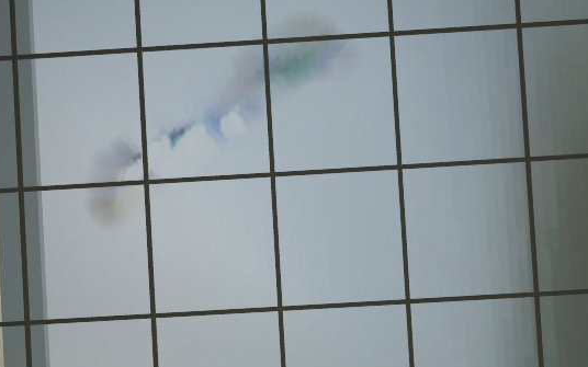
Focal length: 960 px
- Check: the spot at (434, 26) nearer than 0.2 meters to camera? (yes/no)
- No
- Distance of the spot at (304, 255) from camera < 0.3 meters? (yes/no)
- No
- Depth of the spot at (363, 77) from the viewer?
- Roughly 0.421 meters
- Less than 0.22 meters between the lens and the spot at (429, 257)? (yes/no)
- No
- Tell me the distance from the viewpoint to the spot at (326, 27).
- Roughly 0.423 meters
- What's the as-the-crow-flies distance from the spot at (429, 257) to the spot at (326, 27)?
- Roughly 0.111 meters
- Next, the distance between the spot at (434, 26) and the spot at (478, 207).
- Roughly 0.082 meters
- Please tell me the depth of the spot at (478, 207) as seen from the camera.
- Roughly 0.415 meters
